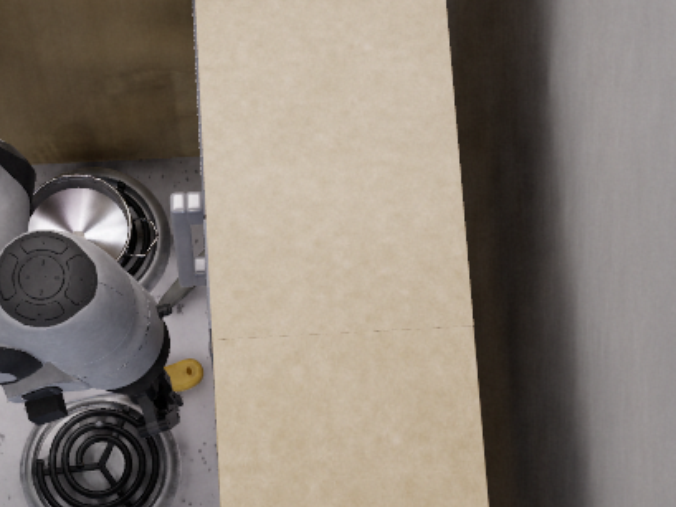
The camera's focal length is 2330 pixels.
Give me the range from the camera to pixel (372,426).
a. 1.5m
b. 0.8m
a. 1.5m
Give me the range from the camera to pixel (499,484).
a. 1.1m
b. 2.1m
b. 2.1m
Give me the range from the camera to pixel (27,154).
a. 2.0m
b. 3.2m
a. 2.0m
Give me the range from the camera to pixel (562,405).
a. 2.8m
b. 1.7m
b. 1.7m
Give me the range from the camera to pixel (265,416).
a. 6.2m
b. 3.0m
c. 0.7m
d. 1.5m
d. 1.5m
